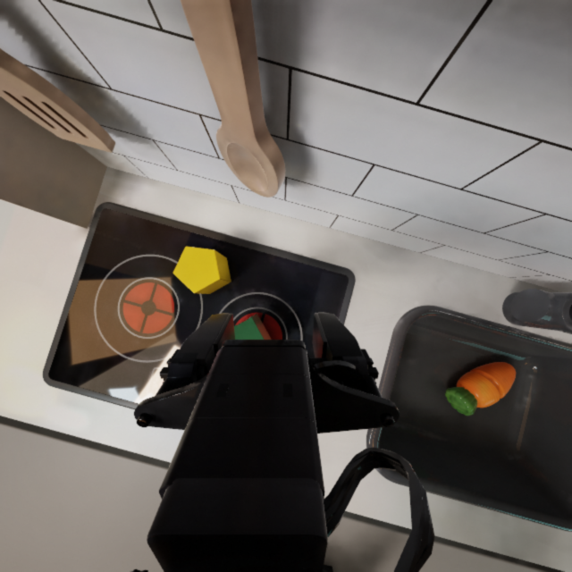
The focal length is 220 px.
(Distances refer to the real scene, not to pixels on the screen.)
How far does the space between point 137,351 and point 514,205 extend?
0.308 meters

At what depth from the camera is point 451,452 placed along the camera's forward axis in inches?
10.22

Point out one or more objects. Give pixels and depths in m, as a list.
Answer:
- wooden slotted spatula [45, 107]: 0.110 m
- yellow block [213, 276]: 0.179 m
- wooden spoon [227, 71]: 0.063 m
- carrot [504, 379]: 0.250 m

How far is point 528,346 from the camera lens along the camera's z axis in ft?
0.794

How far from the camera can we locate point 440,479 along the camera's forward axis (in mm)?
220

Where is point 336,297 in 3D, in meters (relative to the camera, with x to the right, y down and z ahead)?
(0.051, 0.011, 0.220)

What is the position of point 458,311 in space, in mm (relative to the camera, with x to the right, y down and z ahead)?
(179, 26, 226)

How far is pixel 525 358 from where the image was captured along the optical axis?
0.280 m

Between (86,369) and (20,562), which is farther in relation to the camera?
(20,562)

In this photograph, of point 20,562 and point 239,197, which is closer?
point 239,197

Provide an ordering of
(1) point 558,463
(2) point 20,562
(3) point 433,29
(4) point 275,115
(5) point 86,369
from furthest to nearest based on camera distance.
(2) point 20,562, (1) point 558,463, (5) point 86,369, (4) point 275,115, (3) point 433,29

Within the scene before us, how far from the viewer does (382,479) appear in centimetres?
21.7

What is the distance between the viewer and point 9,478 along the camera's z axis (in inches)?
12.72

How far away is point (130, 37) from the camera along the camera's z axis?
0.086 meters

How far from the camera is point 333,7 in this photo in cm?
6.1

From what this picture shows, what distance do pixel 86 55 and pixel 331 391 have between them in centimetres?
18.1

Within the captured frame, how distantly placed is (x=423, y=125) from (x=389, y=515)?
0.323m

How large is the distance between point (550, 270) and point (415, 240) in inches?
4.34
